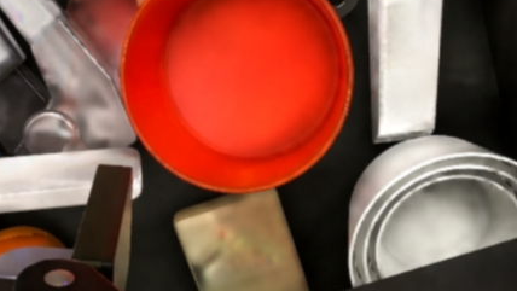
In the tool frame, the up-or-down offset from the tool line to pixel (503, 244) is 5 cm down.
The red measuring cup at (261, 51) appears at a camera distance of 31 cm.
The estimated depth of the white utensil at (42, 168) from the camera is 30 cm.
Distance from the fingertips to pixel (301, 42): 14 cm.
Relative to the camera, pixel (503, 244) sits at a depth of 26 cm.
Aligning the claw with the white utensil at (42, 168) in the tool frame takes 8 cm to the left and 5 cm down.
